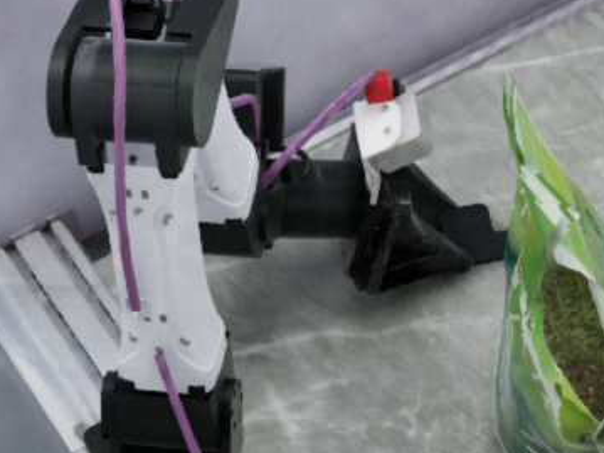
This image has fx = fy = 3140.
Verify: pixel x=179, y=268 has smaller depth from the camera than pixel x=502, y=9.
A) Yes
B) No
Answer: A)
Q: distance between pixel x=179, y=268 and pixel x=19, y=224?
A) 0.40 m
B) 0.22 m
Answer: A)
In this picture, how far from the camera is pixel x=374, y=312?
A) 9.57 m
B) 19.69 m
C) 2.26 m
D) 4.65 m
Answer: C)
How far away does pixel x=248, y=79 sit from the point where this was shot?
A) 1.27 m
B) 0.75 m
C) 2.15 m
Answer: C)
